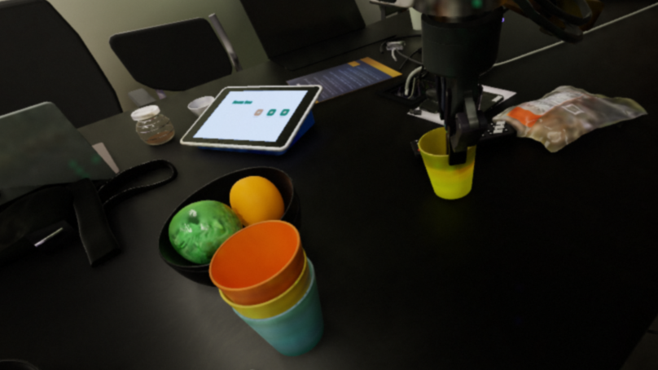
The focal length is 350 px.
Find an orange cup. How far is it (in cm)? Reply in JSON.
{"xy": [273, 262], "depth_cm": 34.9}
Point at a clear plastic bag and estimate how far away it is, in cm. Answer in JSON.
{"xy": [541, 122], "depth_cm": 57.8}
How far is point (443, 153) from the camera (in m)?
0.522
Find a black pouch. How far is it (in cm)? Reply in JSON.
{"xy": [53, 230], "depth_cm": 53.5}
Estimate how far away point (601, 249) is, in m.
0.408
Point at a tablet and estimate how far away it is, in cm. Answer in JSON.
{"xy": [251, 115], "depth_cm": 72.6}
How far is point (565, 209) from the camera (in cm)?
46.5
